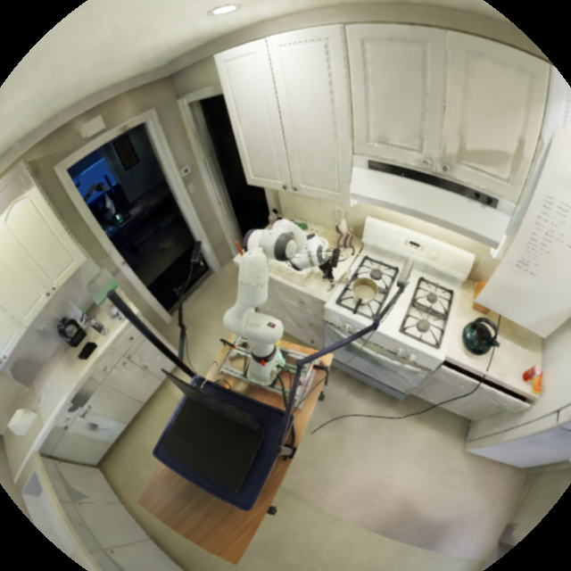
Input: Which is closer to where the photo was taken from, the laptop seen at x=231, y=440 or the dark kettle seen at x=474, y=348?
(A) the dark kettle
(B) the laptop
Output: B
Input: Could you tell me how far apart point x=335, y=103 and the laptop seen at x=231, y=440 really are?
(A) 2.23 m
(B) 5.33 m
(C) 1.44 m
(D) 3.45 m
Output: C
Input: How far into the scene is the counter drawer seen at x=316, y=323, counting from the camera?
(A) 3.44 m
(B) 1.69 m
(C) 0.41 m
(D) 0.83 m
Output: B
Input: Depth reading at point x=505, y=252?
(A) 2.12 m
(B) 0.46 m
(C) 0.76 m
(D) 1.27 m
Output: C
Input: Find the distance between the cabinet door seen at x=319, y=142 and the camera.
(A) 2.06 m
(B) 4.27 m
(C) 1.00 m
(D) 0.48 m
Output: C
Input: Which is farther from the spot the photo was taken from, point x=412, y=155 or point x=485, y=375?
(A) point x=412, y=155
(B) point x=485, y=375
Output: B
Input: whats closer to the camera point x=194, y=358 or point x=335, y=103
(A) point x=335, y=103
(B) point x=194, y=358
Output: A
